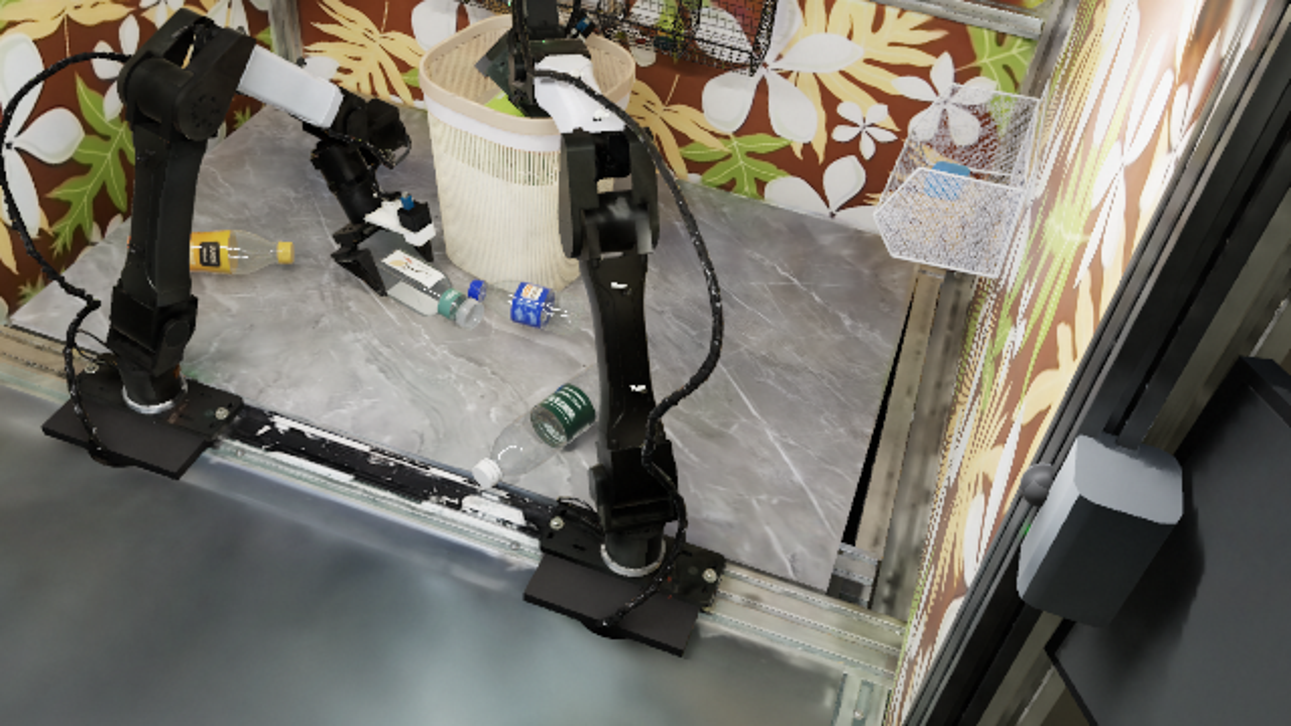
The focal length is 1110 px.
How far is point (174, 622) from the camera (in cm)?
113.1
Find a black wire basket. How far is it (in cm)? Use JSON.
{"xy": [692, 7], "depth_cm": 154.2}
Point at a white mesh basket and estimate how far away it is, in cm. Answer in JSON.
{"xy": [1003, 255], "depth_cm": 119.3}
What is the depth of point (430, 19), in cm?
180.5
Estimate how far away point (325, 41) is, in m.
1.899
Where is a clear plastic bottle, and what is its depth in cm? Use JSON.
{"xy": [416, 275], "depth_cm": 148.0}
